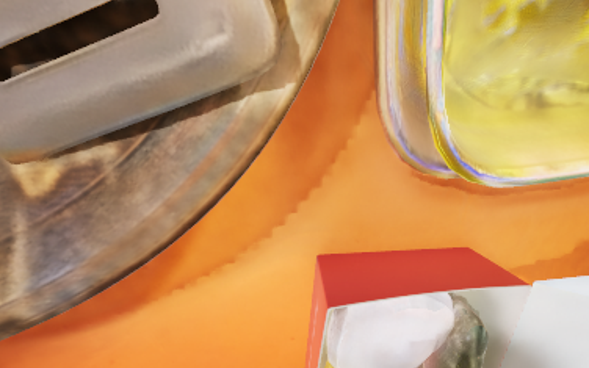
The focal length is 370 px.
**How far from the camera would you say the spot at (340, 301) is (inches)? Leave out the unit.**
6

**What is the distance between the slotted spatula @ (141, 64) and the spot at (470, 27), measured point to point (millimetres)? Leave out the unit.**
135

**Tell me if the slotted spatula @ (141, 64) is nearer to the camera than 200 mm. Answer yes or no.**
Yes.

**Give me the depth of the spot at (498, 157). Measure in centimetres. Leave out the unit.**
15

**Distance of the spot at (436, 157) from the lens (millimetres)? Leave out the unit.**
161

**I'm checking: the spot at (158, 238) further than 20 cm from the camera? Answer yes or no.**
No.

